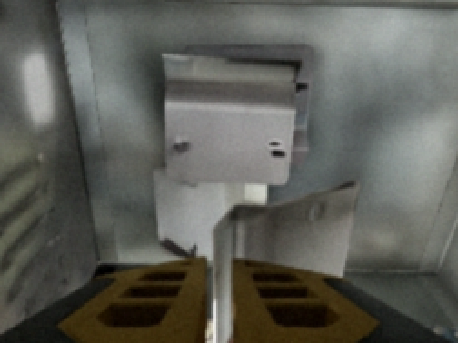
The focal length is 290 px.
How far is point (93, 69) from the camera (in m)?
0.141
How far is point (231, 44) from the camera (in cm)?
13.3
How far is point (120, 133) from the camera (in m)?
0.152
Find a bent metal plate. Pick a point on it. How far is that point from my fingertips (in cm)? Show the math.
Where the fingertips would meet: pixel (219, 279), depth ≈ 9.5 cm
Bent metal plate: pixel (200, 109), depth ≈ 13.6 cm
Ahead = object depth - fingertip depth = 13.6 - 9.5 = 4.1 cm
Right of the fingertips ≈ -0.9 cm
Down from the fingertips ≈ -5.9 cm
Total distance = sqrt(ahead^2 + right^2 + down^2) = sqrt(4.1^2 + (-0.9)^2 + (-5.9)^2) = 7.2 cm
